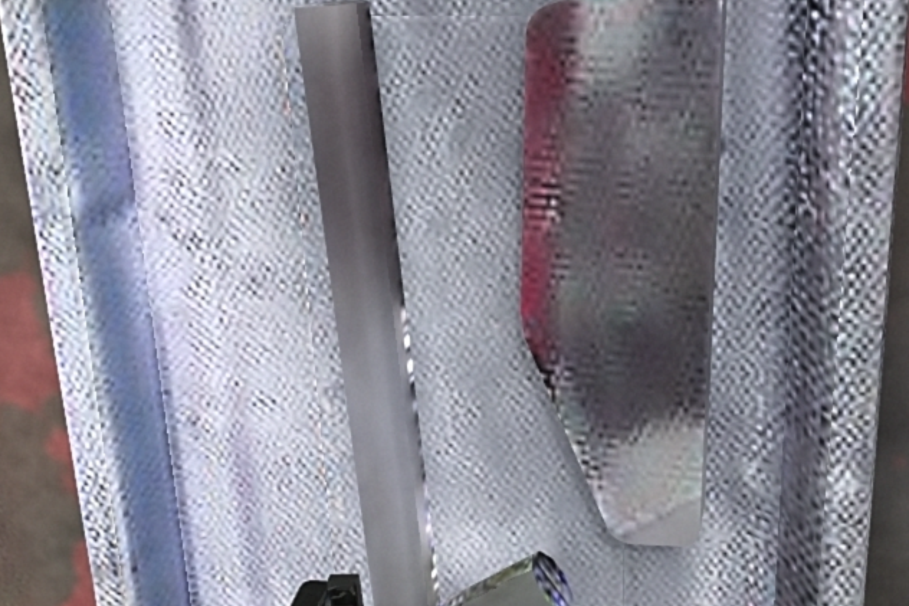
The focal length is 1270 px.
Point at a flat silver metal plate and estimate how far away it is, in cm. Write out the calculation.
Location: (603, 182)
Endpoints: (522, 237), (716, 246)
Size in pixels = sqrt((716 - 522)^2 + (246 - 237)^2) = 194 px
Real size ≈ 4.2 cm
Distance = focal length * real size / size in pixels = 1270 * 4.2 / 194 = 27.5 cm
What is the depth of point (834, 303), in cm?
26.7
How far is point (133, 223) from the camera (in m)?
0.313
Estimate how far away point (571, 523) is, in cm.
31.7
